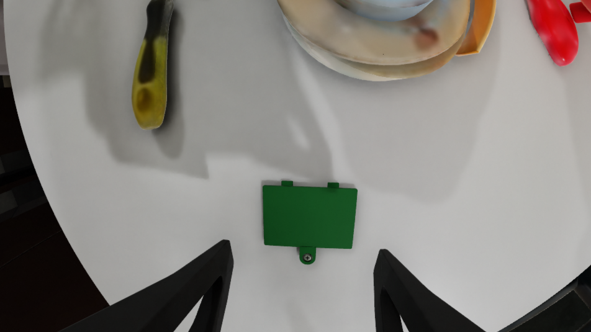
To get my fingers lined up with the dark green battery cover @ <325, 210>, which way and how far do I move sideways in centimetres?
0.9 centimetres right.
Need the left-right offset of the yellow duck toy @ <547, 27> wrt the fingertips. (in centimetres)
14.0 centimetres right.
is it lined up with the point at <330, 74> within 3 centimetres or not
(Y/N)
N.
With respect to the gripper, is the point at <544, 82> located on the left or on the right?
Right.
How far to go forward till I'm level with the dark green battery cover in centimetres?
3.2 centimetres.
Left or right of the gripper: the point at <90, 142>?
Left.
